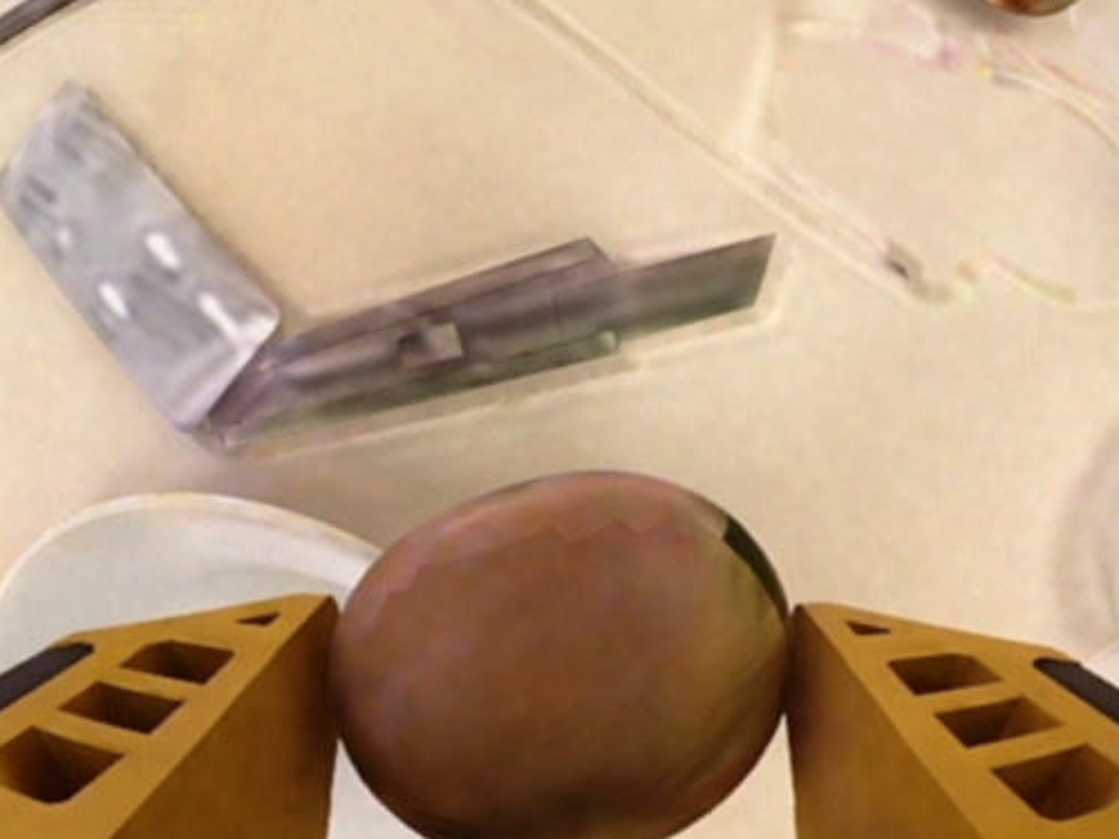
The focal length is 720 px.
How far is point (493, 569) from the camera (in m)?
0.071
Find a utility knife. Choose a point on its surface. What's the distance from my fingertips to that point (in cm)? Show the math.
Where the fingertips would meet: at (564, 630), depth ≈ 9.1 cm
Utility knife: at (578, 289), depth ≈ 18.3 cm
Ahead = object depth - fingertip depth = 18.3 - 9.1 = 9.2 cm
Right of the fingertips ≈ 0.1 cm
Down from the fingertips ≈ -5.0 cm
Straight-line distance = √(ahead² + right² + down²) = √(9.2² + 0.1² + (-5.0)²) = 10.5 cm
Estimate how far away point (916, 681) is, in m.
0.069
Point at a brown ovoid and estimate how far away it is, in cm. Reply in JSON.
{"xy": [641, 694], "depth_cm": 6.7}
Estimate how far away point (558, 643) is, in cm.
6.7
